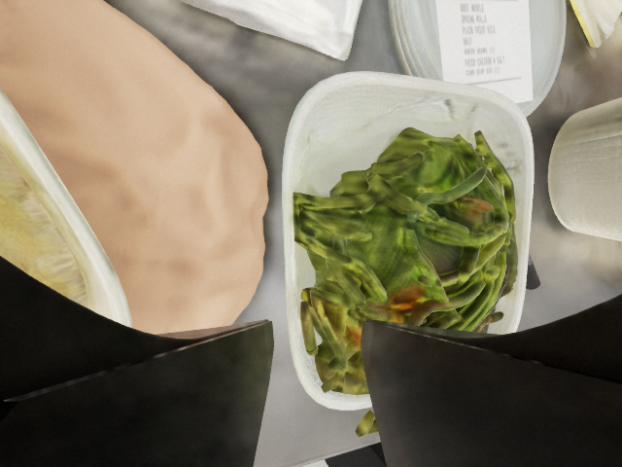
Q1. Am I, at my fingertips, closer than 3.3 centimetres to the green bean at (431,305)? Write 1 for yes and 0 for no.
A1. 0

Q2. Before approaching the surface at (46,118), how far must I move horizontally and vertically to be lined up (cm)?
A2. left 10.4 centimetres, then up 5.9 centimetres

Q3. Estimate the distance between the fingertips and the surface at (360,326). Use cm.
A3. 4.1 centimetres

Q4. Suppose you drive the end effector forward by 3 centimetres. Would you still come up short of the surface at (46,118)? Write 1 for yes and 0 for no.
A4. 1

Q5. Which way is the surface at (224,36), left or right of the gripper jaws?
A5. left

Q6. Along the tool's pointing axis, how far past the tip is the surface at (224,36) (cm)?
A6. 10.3 centimetres

